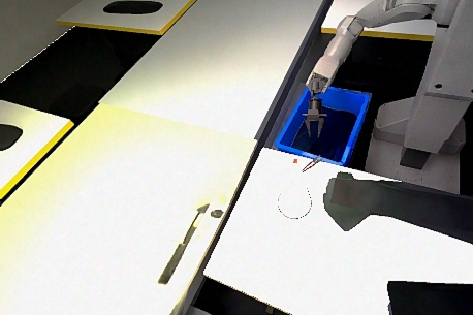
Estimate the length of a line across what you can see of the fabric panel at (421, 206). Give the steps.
Physical span ≈ 11.4 cm
Edge pixels: (418, 222), (424, 192)
Span in pixels = √((424 − 418)² + (222 − 192)²) = 31 px
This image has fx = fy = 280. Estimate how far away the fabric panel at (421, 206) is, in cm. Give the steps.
Distance = focal length × physical span ÷ span in pixels = 280 × 11.4 ÷ 31 = 103.0 cm
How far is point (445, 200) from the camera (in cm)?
96.4
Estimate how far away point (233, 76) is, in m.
1.639
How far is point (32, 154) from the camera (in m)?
1.460
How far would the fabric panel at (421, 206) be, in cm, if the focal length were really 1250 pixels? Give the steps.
Distance = focal length × physical span ÷ span in pixels = 1250 × 11.4 ÷ 31 = 459.7 cm
